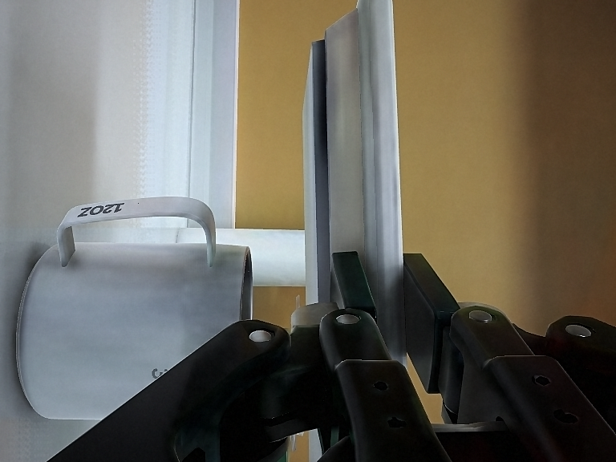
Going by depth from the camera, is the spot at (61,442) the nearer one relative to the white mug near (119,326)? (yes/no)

No

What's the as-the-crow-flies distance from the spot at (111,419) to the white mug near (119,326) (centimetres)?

Straight line: 17.1 cm.

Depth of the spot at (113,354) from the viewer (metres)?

0.257 m or so.

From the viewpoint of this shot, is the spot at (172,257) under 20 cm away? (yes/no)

No

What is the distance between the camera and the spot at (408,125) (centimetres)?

That's 72.8 cm.

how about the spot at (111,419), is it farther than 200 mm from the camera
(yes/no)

No

